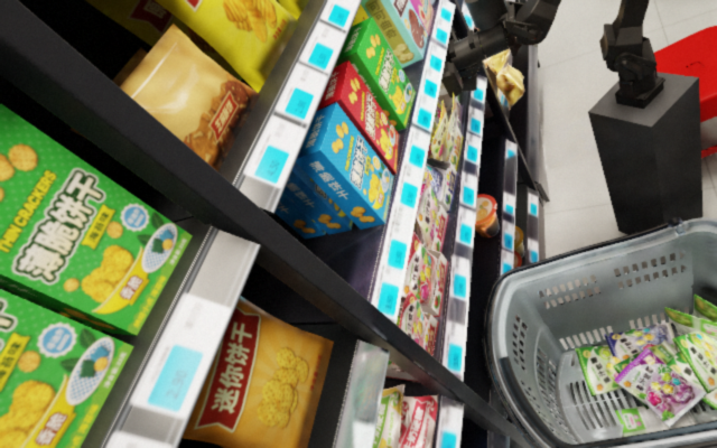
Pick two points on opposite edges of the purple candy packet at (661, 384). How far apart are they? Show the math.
Actual size ≈ 9.3 cm
Edges: (645, 404), (673, 370)
Size in pixels = √((673 - 645)² + (404 - 370)²) = 44 px
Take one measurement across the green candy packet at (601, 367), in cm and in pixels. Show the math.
Actual size ≈ 10.7 cm
Edges: (595, 346), (608, 391)
Size in pixels = √((608 - 595)² + (391 - 346)²) = 47 px
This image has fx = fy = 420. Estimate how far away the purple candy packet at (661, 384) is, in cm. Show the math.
Depth = focal length · actual size / size in pixels = 420 · 9.3 / 44 = 88.8 cm
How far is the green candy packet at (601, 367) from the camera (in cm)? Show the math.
Depth = focal length · actual size / size in pixels = 420 · 10.7 / 47 = 95.6 cm
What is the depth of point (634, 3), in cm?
72.0
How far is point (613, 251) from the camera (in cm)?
82.7
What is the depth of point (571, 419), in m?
0.97
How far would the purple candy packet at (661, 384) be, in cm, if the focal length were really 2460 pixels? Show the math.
Depth = focal length · actual size / size in pixels = 2460 · 9.3 / 44 = 520.0 cm
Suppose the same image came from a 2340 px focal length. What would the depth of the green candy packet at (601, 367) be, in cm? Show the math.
Depth = focal length · actual size / size in pixels = 2340 · 10.7 / 47 = 532.7 cm
